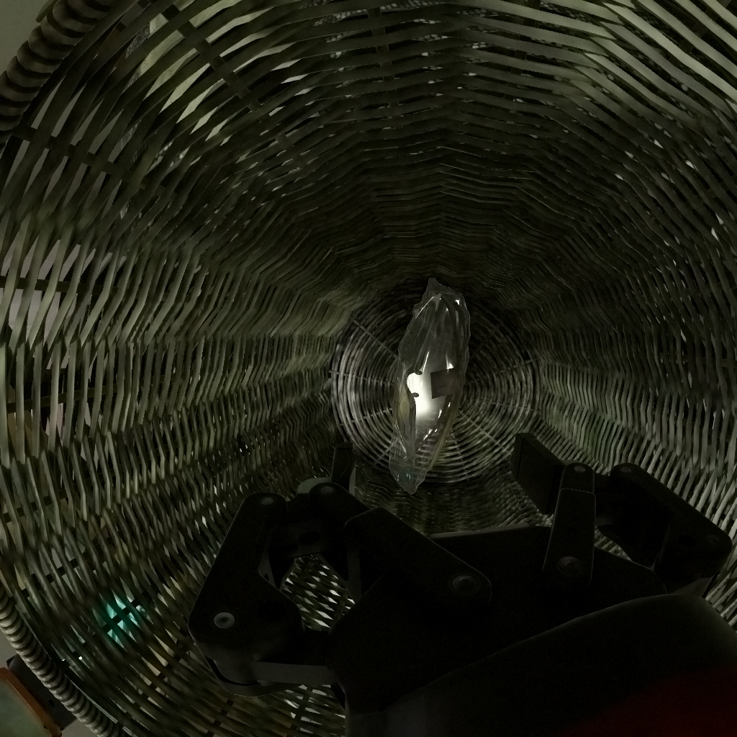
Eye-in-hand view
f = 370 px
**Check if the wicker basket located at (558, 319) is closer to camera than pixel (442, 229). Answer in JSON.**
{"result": false}

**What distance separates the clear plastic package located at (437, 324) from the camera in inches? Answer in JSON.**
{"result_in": 9.7}

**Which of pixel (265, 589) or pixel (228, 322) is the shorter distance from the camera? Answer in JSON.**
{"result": "pixel (265, 589)"}

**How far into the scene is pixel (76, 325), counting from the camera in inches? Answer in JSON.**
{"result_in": 3.1}

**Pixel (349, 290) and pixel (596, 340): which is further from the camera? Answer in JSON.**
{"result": "pixel (349, 290)"}

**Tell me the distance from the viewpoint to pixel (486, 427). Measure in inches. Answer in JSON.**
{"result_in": 11.5}

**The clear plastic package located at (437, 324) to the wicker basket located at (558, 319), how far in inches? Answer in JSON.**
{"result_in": 3.3}

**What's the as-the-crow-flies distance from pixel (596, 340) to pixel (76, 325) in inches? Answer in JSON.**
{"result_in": 9.5}

